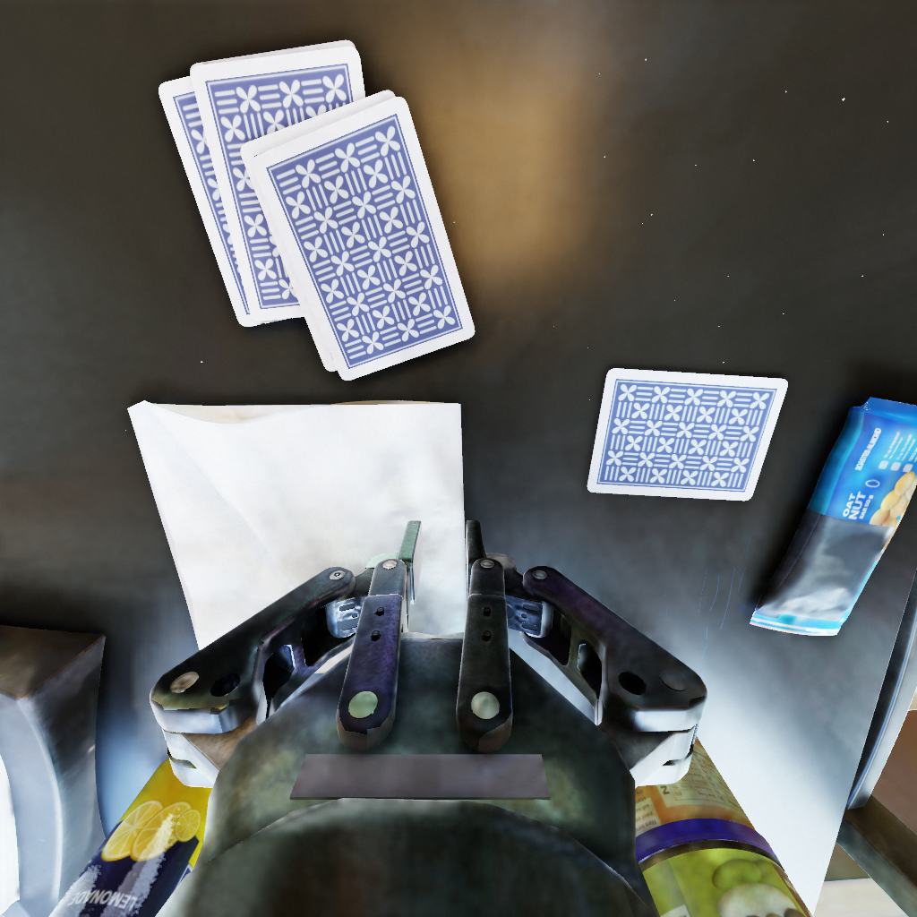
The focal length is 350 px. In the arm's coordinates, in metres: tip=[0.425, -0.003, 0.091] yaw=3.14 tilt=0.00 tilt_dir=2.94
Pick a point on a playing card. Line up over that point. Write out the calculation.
Playing card: at (293, 98)
Where the gripper would land: (445, 526)
Offset right in the picture ~ -0.054 m
Offset up in the picture ~ 0.181 m
Picture right, in the arm's axes = (cos(yaw), sin(yaw)) = (cos(3.14), sin(3.14)) = (-1.000, 0.002)
Picture up, in the arm's axes = (-sin(yaw), cos(yaw)) = (-0.002, -1.000)
Move = offset right * picture right + offset up * picture up = -0.054 * (-1.000, 0.002) + 0.181 * (-0.002, -1.000) = (0.054, -0.181) m
Goal = tip + move = (0.425, -0.003) + (0.054, -0.181) = (0.479, -0.184) m
Distance to move = sqrt(0.054**2 + (-0.181)**2) = 0.189 m
Lined up to begin with (within 0.02 m)? 0.189 >= 0.02, so no
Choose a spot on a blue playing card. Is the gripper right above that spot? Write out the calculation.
Blue playing card: at (721, 458)
Where the gripper would land: (445, 526)
Offset right in the picture ~ 0.142 m
Offset up in the picture ~ 0.038 m
Picture right, in the arm's axes = (cos(yaw), sin(yaw)) = (cos(3.14), sin(3.14)) = (-1.000, 0.002)
Picture up, in the arm's axes = (-sin(yaw), cos(yaw)) = (-0.002, -1.000)
Move = offset right * picture right + offset up * picture up = 0.142 * (-1.000, 0.002) + 0.038 * (-0.002, -1.000) = (-0.142, -0.038) m
Goal = tip + move = (0.425, -0.003) + (-0.142, -0.038) = (0.283, -0.041) m
Distance to move = sqrt((-0.142)**2 + (-0.038)**2) = 0.147 m
Lined up (within 0.02 m)? 0.147 >= 0.02, so no
